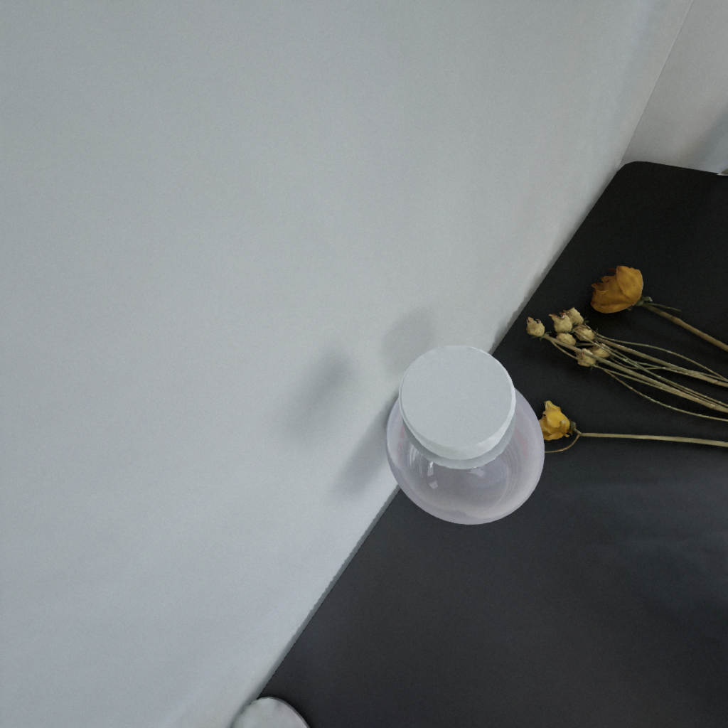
**Question:** What is the true 3D distance from the open yellow dried rose stem at column 555, row 421 to the beige spray rose stem at column 572, row 315 (inches)? Digits only.
**Answer:** 3.9

**Question:** Which has the larger depth value, the spot at pixel column 367, row 665 or the beige spray rose stem at column 572, row 315?
**Answer:** beige spray rose stem at column 572, row 315

**Question:** Can you tell if the spot at pixel column 484, row 649 is more than 6.1 inches away from the camera?
**Answer:** Yep.

